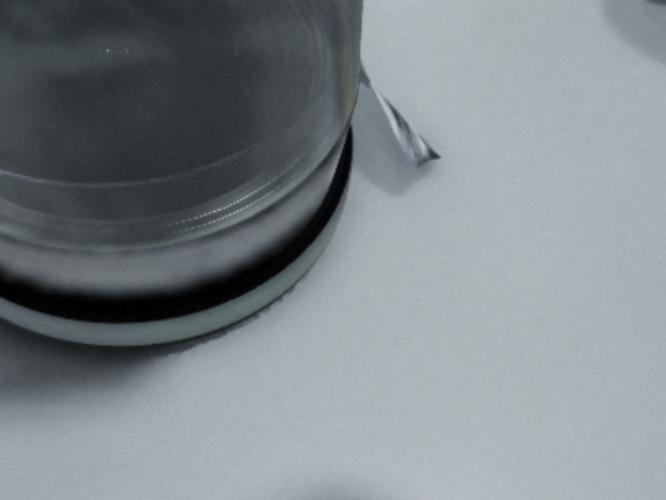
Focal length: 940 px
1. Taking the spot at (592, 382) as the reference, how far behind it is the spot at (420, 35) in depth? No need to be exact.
0.08m more distance.
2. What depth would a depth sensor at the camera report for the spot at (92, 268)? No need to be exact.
Depth: 0.27m.
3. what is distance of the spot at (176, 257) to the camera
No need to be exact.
It's roughly 0.27m from the lens.
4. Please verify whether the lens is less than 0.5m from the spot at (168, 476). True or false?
true
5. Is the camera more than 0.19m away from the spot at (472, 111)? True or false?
true
